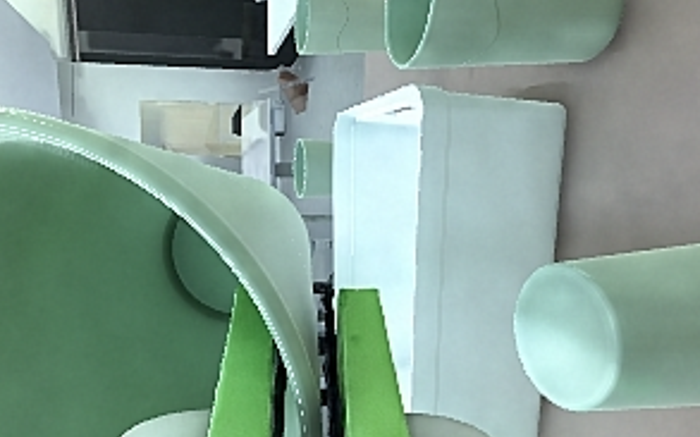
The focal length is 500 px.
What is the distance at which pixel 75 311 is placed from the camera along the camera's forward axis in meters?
0.144

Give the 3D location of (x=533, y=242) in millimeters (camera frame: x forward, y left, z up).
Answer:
(457, -162, -24)

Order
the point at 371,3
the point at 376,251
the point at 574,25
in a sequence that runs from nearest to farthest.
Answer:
the point at 574,25, the point at 376,251, the point at 371,3

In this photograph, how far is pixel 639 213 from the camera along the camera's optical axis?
15.24 inches

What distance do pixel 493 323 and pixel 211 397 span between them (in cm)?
34.8

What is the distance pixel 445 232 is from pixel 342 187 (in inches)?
9.76

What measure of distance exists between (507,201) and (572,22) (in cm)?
14.0

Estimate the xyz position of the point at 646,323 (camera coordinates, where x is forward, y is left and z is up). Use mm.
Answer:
(203, -116, -43)

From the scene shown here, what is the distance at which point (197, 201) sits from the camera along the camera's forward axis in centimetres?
5.7

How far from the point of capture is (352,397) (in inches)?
2.36

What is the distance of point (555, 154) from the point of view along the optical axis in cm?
45.6

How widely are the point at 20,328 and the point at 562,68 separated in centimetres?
46.5

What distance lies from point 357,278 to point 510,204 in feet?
0.886

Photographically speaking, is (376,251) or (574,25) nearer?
(574,25)

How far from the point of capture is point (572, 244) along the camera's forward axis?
450mm

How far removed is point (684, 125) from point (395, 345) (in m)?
0.436

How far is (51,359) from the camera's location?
12.8 centimetres

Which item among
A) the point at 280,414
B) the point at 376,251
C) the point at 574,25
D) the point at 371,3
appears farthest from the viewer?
the point at 371,3

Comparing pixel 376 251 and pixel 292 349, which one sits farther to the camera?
pixel 376 251

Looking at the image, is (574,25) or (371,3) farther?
(371,3)

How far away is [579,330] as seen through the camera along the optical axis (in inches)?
8.64

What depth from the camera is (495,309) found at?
17.70 inches

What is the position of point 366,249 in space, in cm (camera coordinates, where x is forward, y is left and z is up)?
(66.2, -2.0, -4.4)
